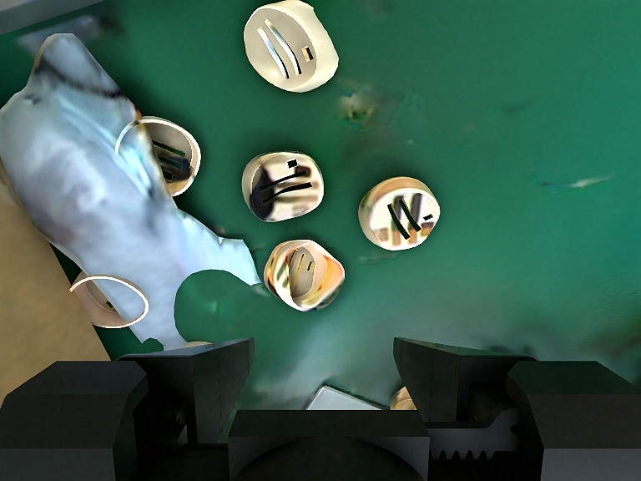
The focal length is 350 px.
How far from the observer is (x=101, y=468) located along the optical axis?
89 millimetres

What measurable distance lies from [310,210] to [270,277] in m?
0.068

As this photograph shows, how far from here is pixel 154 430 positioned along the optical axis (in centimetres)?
11.2

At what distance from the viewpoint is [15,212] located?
0.237 meters

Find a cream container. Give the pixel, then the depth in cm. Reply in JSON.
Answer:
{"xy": [380, 216], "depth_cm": 26.2}

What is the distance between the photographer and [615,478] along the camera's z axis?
90 millimetres

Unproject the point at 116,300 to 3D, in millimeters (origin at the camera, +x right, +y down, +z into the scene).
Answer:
(-164, 48, 282)

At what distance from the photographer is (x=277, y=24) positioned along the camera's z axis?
0.760 feet

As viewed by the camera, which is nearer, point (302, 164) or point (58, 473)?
point (58, 473)

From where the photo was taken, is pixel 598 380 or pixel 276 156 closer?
pixel 598 380

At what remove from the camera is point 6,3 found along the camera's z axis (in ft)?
0.694

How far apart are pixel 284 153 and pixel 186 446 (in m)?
0.192

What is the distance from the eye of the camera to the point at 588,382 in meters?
0.102

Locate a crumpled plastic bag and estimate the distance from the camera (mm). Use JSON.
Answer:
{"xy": [88, 178], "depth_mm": 227}

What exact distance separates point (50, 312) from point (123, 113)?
0.484ft

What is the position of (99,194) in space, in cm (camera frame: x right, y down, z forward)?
(-14.6, -3.1, 23.1)

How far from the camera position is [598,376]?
10.5cm

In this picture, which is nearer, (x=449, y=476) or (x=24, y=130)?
(x=449, y=476)

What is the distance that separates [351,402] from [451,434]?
250 millimetres
